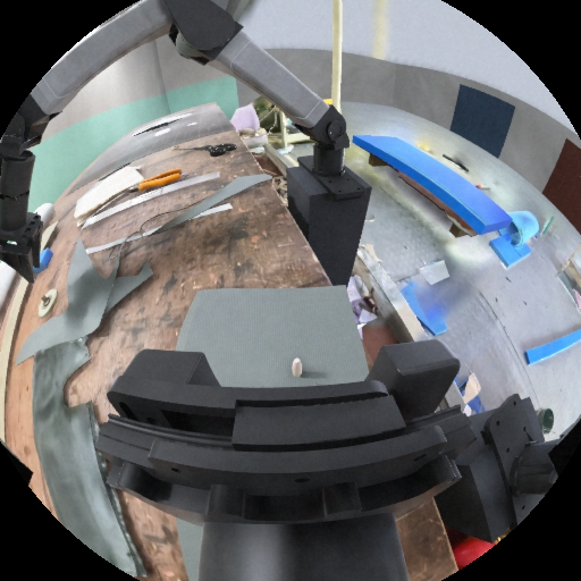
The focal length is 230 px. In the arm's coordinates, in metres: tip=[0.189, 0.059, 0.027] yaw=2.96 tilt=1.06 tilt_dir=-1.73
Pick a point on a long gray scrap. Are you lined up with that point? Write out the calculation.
Long gray scrap: pixel (235, 188)
Spot straight below the gripper: (291, 397)
Offset right in the image ≈ -0.094 m
Offset up in the image ≈ 0.369 m
Image right, in the arm's axes = (cos(yaw), sin(yaw)) = (cos(2.96), sin(2.96)) = (-0.984, 0.181)
Image up, in the arm's axes = (-sin(yaw), cos(yaw)) = (-0.181, -0.984)
Move = offset right × image right + offset up × image up = -0.094 × (-0.984, 0.181) + 0.369 × (-0.181, -0.984) = (0.026, -0.380) m
Target = tip + move = (0.189, 0.059) + (0.026, -0.380) = (0.215, -0.321) m
Length of the move = √(0.026² + (-0.380)²) = 0.381 m
Lined up (within 0.02 m)? 0.381 ≥ 0.02, so no
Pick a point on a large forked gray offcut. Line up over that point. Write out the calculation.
Large forked gray offcut: pixel (86, 284)
Spot straight below the gripper: (291, 397)
Offset right in the image ≈ -0.350 m
Offset up in the image ≈ 0.154 m
Image right, in the arm's axes = (cos(yaw), sin(yaw)) = (cos(2.96), sin(2.96)) = (-0.984, 0.181)
Image up, in the arm's axes = (-sin(yaw), cos(yaw)) = (-0.181, -0.984)
Move = offset right × image right + offset up × image up = -0.350 × (-0.984, 0.181) + 0.154 × (-0.181, -0.984) = (0.317, -0.215) m
Target = tip + move = (0.189, 0.059) + (0.317, -0.215) = (0.506, -0.156) m
Length of the move = √(0.317² + (-0.215)²) = 0.383 m
Lined up before moving (within 0.02 m)? 0.383 ≥ 0.02, so no
